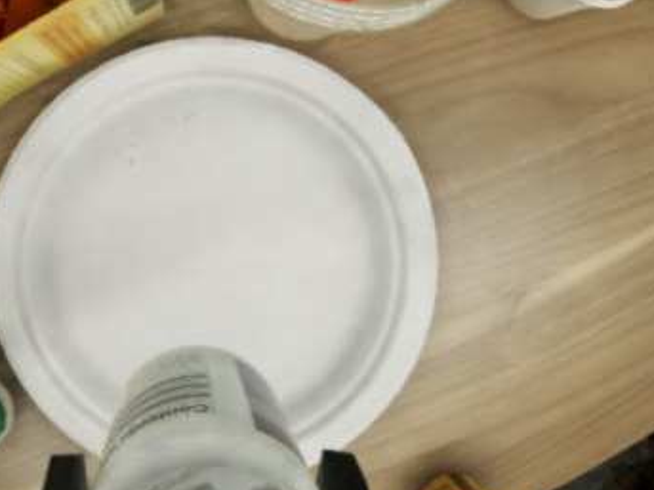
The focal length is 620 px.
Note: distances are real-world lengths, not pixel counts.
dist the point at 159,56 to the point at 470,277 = 19 centimeters
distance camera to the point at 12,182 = 26 centimeters
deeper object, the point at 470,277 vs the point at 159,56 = the point at 470,277
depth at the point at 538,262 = 34 centimeters
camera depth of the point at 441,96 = 32 centimeters
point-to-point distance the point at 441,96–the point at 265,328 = 15 centimeters
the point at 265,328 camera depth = 31 centimeters
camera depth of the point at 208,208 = 30 centimeters
